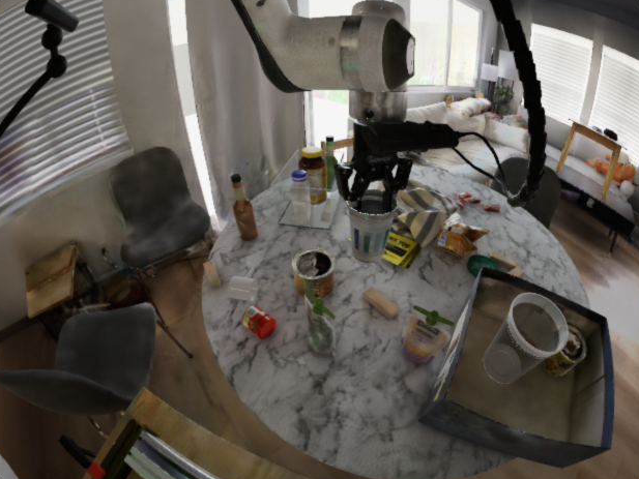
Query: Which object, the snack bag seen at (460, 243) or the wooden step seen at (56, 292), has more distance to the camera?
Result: The wooden step is further.
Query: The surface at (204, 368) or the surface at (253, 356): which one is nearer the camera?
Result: The surface at (253, 356) is in front.
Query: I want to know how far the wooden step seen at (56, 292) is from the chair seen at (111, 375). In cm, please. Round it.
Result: They're about 93 cm apart.
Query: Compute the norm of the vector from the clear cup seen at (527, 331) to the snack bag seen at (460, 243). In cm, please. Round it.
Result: I get 27 cm.
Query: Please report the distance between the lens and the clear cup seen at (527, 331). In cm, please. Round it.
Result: Close to 38 cm.
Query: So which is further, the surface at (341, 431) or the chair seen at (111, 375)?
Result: It's the chair seen at (111, 375).
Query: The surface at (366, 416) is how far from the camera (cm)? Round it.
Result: Looks like 36 cm.
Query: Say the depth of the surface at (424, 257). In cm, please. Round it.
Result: Somewhere near 63 cm.
